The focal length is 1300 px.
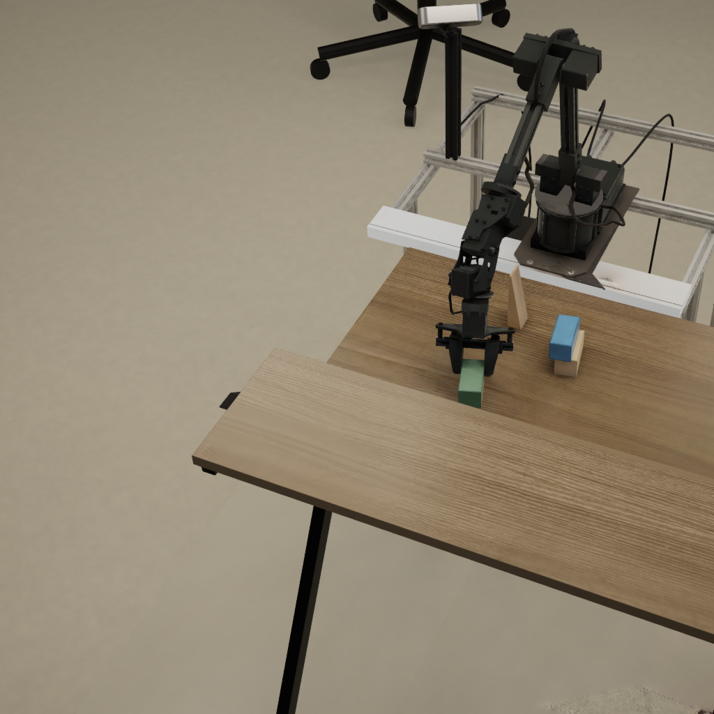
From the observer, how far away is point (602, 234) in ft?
6.528

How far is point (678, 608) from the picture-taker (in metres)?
1.314

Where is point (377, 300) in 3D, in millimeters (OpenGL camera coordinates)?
(30, 82, -1893)

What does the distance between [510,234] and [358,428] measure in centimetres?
96.4

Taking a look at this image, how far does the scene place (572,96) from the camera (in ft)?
5.757

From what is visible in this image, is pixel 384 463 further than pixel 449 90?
No

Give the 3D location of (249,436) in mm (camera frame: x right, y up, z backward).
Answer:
(-126, -92, -1520)

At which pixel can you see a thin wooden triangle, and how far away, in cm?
(516,307), 180.6 cm

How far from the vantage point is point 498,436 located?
1.499m

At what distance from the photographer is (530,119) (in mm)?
1656

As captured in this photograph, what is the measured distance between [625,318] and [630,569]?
56.3 centimetres

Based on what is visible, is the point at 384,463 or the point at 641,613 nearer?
the point at 641,613

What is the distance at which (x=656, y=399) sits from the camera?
1717 mm

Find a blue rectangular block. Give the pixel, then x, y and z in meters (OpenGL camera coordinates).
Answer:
[567,337], at (0.278, 0.026, -1.727)

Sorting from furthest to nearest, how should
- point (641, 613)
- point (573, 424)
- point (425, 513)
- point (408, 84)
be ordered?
point (408, 84) → point (573, 424) → point (425, 513) → point (641, 613)

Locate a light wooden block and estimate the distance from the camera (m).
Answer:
(571, 368), 1.746 m

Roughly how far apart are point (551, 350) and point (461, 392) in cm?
14.7

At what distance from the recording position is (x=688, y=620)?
4.273 ft

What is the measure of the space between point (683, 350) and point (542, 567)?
21.41 inches

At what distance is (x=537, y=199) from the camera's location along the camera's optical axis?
6.282ft
